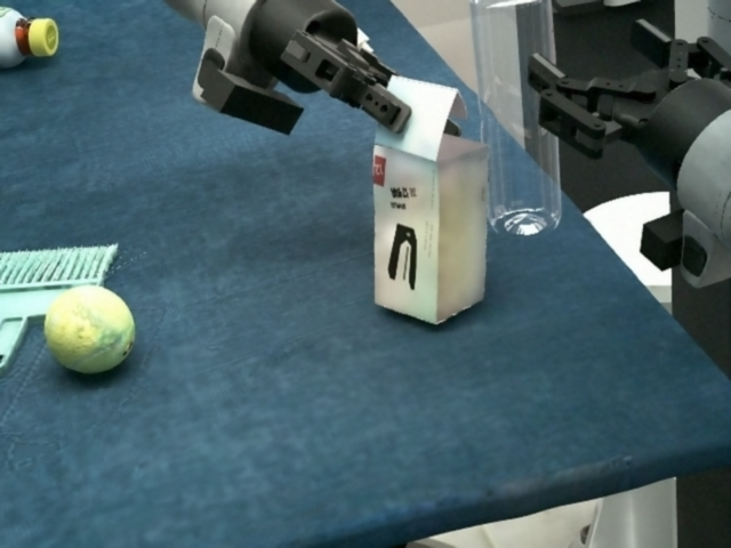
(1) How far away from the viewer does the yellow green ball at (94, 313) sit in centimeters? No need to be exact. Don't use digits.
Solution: one hundred twenty-four centimetres
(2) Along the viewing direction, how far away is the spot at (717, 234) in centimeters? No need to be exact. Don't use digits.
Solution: one hundred eleven centimetres
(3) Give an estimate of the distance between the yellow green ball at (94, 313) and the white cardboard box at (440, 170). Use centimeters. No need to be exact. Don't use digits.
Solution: twenty-seven centimetres
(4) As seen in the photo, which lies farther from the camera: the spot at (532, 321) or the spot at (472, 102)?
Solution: the spot at (472, 102)
